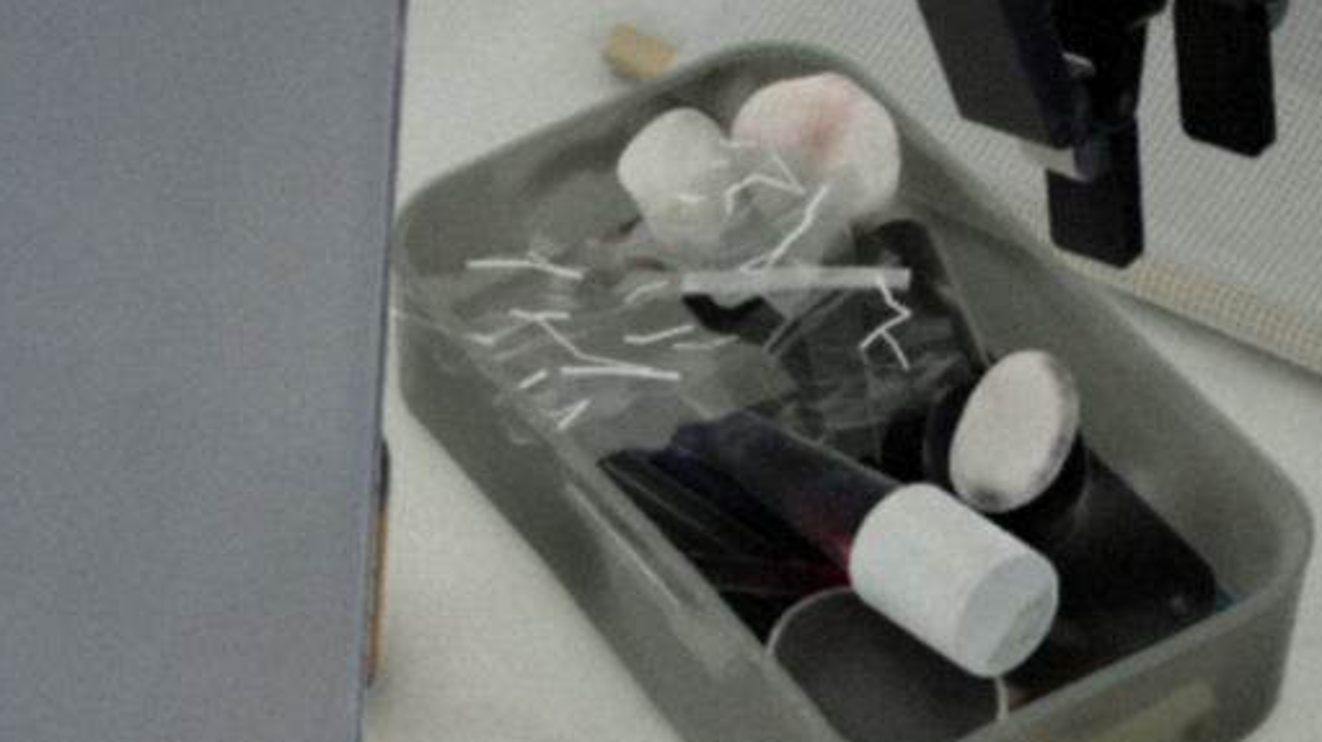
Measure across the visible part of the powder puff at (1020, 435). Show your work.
Real span ≈ 2.7 cm
Edge pixels: (965, 407), (1065, 458)
Span in pixels = √((1065 − 965)² + (458 − 407)²) = 112 px
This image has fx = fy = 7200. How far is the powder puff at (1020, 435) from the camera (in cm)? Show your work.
Depth = focal length × real span / span in pixels = 7200 × 2.7 / 112 = 173.6 cm
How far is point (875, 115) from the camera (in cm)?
177.3
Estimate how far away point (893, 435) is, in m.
1.742
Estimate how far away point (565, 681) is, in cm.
169.8
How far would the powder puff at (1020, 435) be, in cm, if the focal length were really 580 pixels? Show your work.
Depth = focal length × real span / span in pixels = 580 × 2.7 / 112 = 14.0 cm
